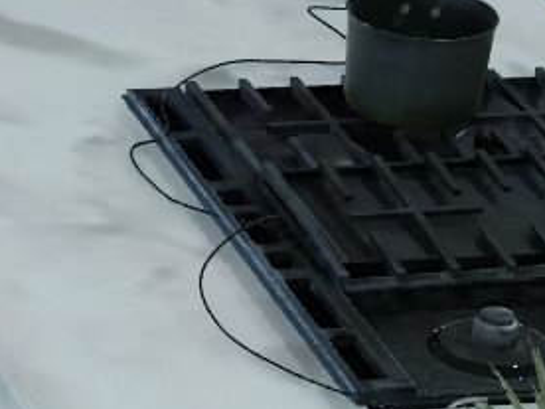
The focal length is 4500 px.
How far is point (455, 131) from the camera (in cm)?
503.1
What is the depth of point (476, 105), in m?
4.913
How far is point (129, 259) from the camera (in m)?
4.621
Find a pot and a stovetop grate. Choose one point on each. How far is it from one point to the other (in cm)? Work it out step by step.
Pot: pixel (429, 52), depth ≈ 483.6 cm
Stovetop grate: pixel (253, 99), depth ≈ 494.9 cm
Offset in the image plane ≈ 18.6 cm
Depth offset = 494.9 − 483.6 = 11.3 cm
Straight-line distance = √(offset in the image plane² + depth offset²) = √(18.6² + 11.3²) = 21.8 cm
